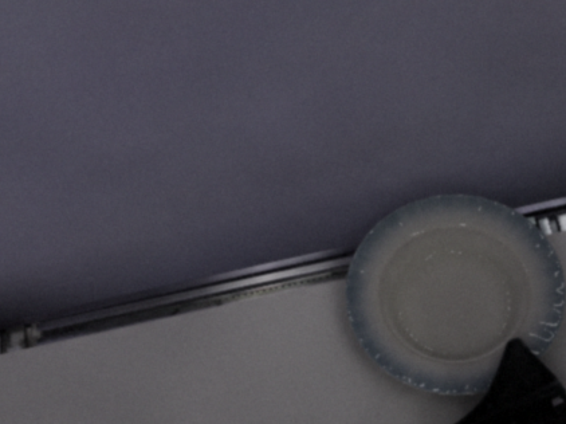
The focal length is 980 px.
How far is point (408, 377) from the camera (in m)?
0.931
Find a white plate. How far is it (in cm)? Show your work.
Pixel: (443, 328)
Edges: (362, 348), (546, 237)
Span in the image = √((546 - 362)² + (348 - 237)²) = 215 px
True span ≈ 21.0 cm
Distance from the camera = focal length × true span / span in the image = 980 × 21.0 / 215 = 95.7 cm
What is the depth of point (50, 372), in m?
1.059
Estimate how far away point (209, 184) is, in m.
0.958
